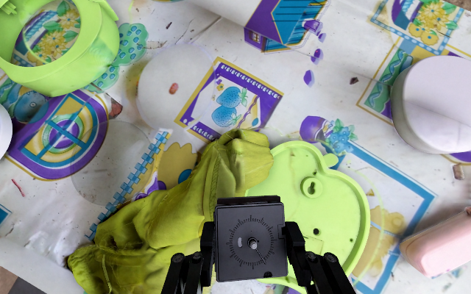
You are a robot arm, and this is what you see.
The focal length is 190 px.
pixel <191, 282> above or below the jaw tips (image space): below
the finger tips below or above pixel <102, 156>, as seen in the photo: below
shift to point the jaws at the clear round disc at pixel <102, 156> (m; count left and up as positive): [+0.201, +0.000]
